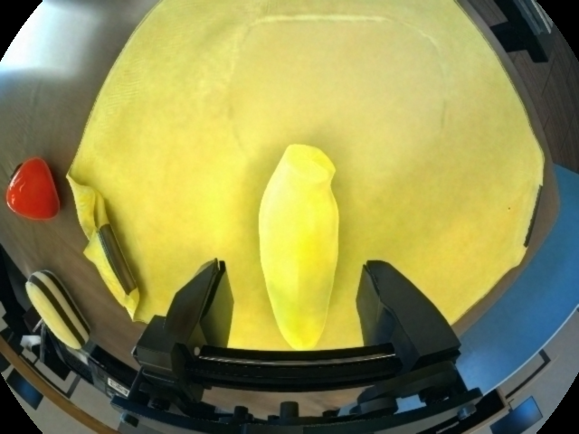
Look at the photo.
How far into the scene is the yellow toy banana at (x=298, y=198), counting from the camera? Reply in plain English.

Its depth is about 7.0 centimeters.

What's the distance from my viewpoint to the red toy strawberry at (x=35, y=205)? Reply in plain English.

About 7.7 centimeters.

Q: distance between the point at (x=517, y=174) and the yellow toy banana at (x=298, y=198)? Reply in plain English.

Somewhere around 15.2 centimeters.

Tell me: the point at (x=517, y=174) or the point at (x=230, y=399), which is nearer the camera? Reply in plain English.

The point at (x=517, y=174) is closest.

